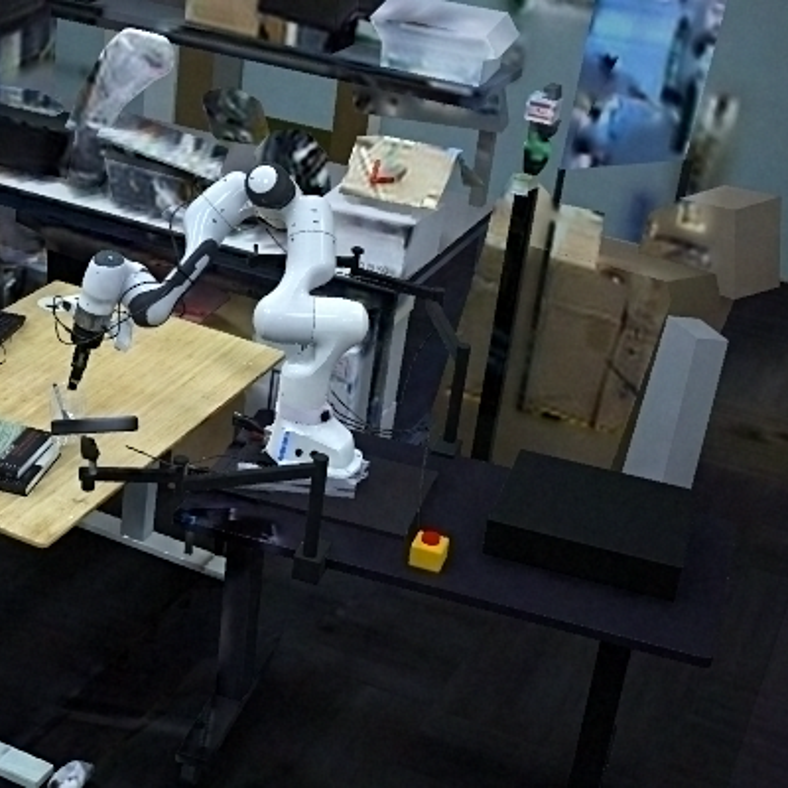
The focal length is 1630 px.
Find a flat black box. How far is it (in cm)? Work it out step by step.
Location: (643, 532)
Endpoints: (496, 499), (687, 546)
Apparent size = sqrt((687 - 496)^2 + (546 - 499)^2) = 197 px
Actual size: about 41.9 cm
Depth = focal length * actual size / apparent size = 1630 * 41.9 / 197 = 346.7 cm
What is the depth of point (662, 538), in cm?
353.2
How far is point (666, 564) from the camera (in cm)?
344.4
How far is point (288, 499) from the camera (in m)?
3.69
